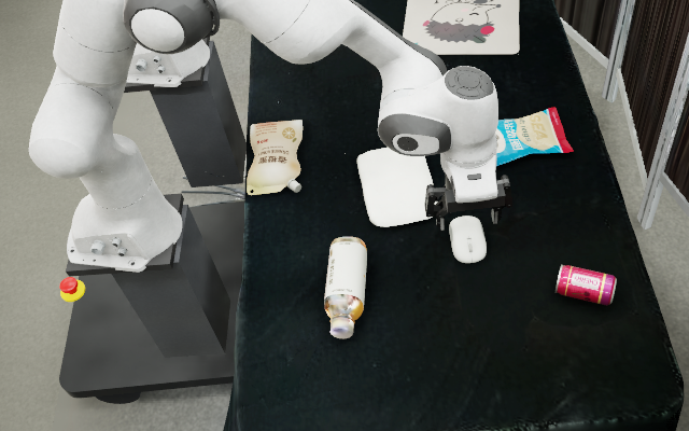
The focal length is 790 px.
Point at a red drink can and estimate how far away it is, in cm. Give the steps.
Location: (584, 289)
Endpoints: (557, 278), (614, 291)
Span in the image = sqrt((614 - 557)^2 + (291 - 278)^2) = 58 px
Actual span: about 9.2 cm
Distance = focal length * actual span / span in the image = 790 * 9.2 / 58 = 125.3 cm
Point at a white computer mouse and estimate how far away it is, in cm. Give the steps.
Location: (473, 234)
Endpoints: (451, 242), (484, 236)
Span in the image = sqrt((484 - 451)^2 + (242 - 236)^2) = 34 px
Actual span: about 5.9 cm
Distance = focal length * actual span / span in the image = 790 * 5.9 / 34 = 137.1 cm
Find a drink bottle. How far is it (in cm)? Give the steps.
Location: (346, 258)
Endpoints: (326, 279), (365, 281)
Span in the image = sqrt((365 - 326)^2 + (281 - 279)^2) = 39 px
Actual span: about 6.8 cm
Distance = focal length * actual span / span in the image = 790 * 6.8 / 39 = 137.7 cm
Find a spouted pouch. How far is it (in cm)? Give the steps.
Location: (264, 172)
Endpoints: (254, 156), (296, 158)
Span in the image = sqrt((296 - 254)^2 + (158 - 156)^2) = 42 px
Actual span: about 9.0 cm
Distance = focal length * actual span / span in the image = 790 * 9.0 / 42 = 169.3 cm
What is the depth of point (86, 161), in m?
1.209
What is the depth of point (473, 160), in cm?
120.7
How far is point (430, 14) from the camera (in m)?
1.844
